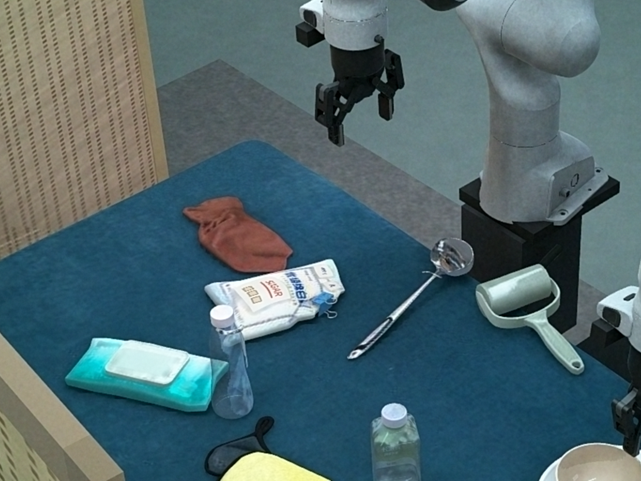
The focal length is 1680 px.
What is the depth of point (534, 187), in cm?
264.9
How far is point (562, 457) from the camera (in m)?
2.191
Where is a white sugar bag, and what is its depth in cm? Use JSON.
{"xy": [271, 291], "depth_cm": 253.7}
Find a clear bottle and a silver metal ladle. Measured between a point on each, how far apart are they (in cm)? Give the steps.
Clear bottle: at (227, 370), depth ≈ 231.7 cm
Silver metal ladle: at (460, 261), depth ≈ 262.1 cm
Gap across the image ≈ 36.6 cm
Depth gap = 262.1 − 231.7 = 30.4 cm
Straight-line distance = √(gap across the image² + depth gap²) = √(36.6² + 30.4²) = 47.6 cm
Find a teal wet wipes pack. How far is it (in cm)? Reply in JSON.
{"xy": [119, 365], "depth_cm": 241.3}
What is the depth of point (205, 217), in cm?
272.5
